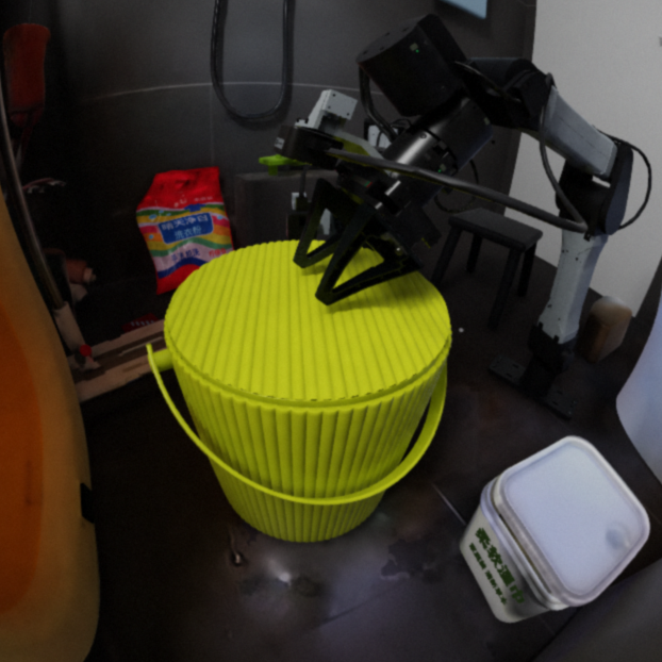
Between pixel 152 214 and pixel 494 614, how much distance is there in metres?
1.04

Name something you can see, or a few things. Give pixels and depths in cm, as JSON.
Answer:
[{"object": "low stool", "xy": [474, 219], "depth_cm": 78.2}, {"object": "laundry detergent bag", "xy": [175, 222], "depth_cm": 80.5}, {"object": "yellow bucket", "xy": [287, 486], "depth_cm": 26.8}, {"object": "brown block", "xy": [607, 316], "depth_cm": 67.7}]

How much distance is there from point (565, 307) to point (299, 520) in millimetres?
477

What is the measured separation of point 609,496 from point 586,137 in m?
0.40

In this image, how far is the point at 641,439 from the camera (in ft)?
1.55

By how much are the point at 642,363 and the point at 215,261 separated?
77.8 centimetres

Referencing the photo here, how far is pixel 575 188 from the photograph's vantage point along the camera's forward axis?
367mm

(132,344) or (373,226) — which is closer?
(373,226)

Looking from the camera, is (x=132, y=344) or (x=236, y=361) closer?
(x=236, y=361)

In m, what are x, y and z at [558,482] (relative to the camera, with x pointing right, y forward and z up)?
(0.244, 0.296, -0.163)

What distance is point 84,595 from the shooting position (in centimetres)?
21.7

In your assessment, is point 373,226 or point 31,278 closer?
point 373,226

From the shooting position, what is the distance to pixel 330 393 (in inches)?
8.30

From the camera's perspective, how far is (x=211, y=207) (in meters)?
0.85

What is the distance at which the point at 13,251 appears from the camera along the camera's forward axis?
1.029ft

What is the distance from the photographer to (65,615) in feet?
0.56

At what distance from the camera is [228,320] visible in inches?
10.38

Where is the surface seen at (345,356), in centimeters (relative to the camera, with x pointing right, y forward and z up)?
(1.0, 23.9, -1.7)
